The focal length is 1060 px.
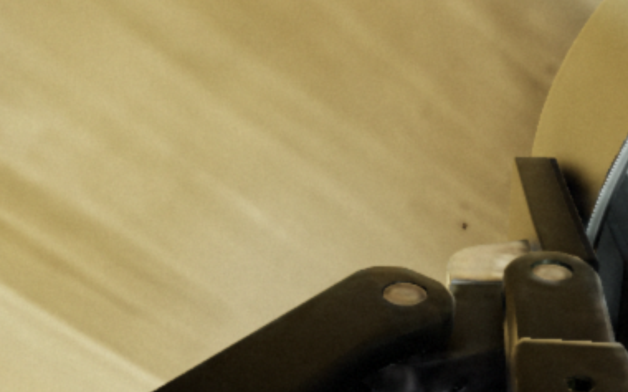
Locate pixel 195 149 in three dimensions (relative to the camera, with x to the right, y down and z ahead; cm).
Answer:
(-2.6, -1.0, 24.2)

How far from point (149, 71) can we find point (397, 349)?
0.132 meters

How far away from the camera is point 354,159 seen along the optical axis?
0.244 meters

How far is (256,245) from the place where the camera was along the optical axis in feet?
0.827

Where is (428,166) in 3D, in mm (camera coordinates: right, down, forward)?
(27, -7, 245)

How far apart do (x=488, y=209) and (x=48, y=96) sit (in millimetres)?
103

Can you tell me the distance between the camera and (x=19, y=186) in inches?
9.61

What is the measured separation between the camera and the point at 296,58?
0.234 metres

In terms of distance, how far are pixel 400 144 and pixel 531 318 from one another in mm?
128

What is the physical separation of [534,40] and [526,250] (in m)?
0.099

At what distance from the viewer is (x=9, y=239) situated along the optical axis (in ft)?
0.818

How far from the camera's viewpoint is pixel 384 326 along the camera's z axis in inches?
4.62

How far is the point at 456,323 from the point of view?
5.07 inches

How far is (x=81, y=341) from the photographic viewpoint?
0.261m

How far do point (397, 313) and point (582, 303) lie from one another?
0.021m

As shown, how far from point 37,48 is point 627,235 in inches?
5.52

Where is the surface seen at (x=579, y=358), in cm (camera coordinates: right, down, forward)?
(2.6, 1.6, 10.3)

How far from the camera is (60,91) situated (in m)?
0.235
